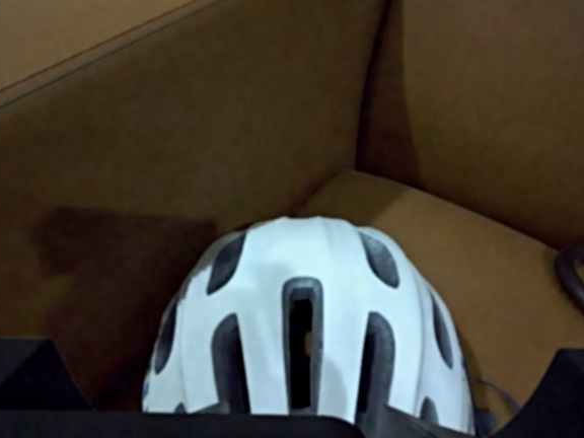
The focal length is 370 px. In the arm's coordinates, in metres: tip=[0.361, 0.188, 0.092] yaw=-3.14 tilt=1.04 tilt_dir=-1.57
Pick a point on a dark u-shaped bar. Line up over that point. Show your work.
Dark u-shaped bar: pixel (569, 261)
Where the gripper would land: (302, 426)
Gap right in the image: about 0.259 m
Gap up in the image: about 0.161 m
Image right, in the arm's axes = (cos(yaw), sin(yaw)) = (cos(-3.14), sin(-3.14)) = (-1.000, -0.002)
Image up, in the arm's axes = (-sin(yaw), cos(yaw)) = (0.002, -1.000)
Move = gap right * image right + gap up * image up = 0.259 * (-1.000, -0.002) + 0.161 * (0.002, -1.000) = (-0.259, -0.162) m
New position = tip + move = (0.361, 0.188) + (-0.259, -0.162) = (0.102, 0.026) m
Distance to move = sqrt((-0.259)^2 + (-0.162)^2) = 0.305 m
Already lined up (within 0.02 m)? 0.305 >= 0.02, so no
